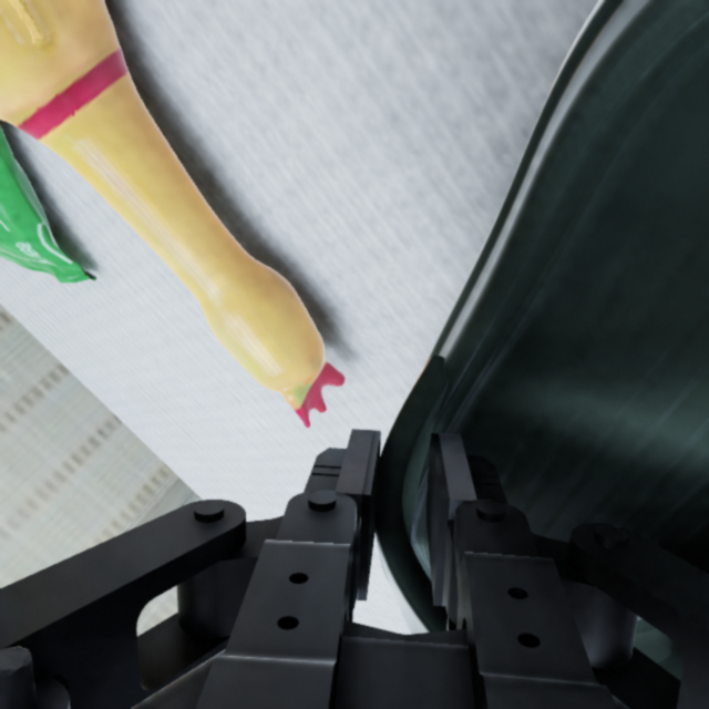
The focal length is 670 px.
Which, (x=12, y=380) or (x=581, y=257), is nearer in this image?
(x=581, y=257)

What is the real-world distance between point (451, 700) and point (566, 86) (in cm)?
8.8

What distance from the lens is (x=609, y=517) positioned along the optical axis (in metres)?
0.187

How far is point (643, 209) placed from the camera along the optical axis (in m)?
0.115

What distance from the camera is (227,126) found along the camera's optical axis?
22.7 centimetres

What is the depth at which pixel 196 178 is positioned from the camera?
254mm

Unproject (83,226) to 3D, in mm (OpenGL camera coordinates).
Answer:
(-129, 61, -320)

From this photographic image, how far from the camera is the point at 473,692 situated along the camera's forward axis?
0.074m

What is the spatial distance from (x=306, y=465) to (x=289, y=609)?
0.986 ft

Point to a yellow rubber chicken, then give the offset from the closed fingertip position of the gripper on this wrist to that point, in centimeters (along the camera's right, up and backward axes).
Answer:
(284, 347), offset (-3.7, 3.2, -9.5)

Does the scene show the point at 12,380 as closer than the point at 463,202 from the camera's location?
No

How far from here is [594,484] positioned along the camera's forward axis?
7.04 inches

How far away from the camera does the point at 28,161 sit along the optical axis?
30.5 centimetres

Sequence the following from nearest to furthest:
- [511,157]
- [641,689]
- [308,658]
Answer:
[308,658], [641,689], [511,157]

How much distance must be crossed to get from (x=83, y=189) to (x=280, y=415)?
0.143 metres

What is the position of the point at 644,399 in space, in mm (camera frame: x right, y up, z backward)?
(64, -10, -148)

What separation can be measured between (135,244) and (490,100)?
7.53 inches

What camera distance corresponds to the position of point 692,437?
15.1cm
